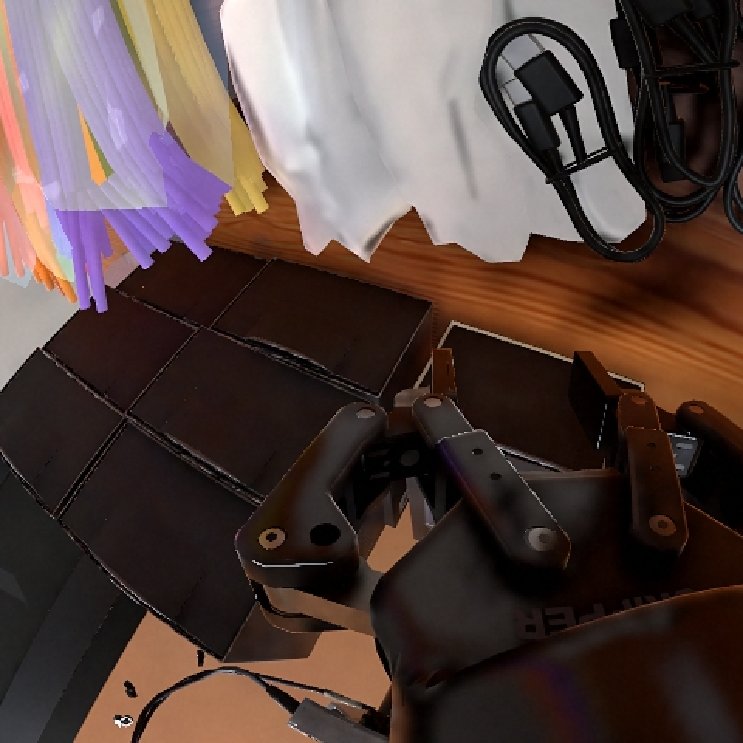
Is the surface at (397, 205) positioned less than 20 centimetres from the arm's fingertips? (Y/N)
Y
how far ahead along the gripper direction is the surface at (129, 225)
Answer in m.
Approx. 0.020 metres
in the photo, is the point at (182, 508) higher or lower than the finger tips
Lower
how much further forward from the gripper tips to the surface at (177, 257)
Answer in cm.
Approx. 10.2 centimetres
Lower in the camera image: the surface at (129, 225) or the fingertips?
The fingertips
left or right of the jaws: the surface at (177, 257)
Left
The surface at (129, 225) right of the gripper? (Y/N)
N
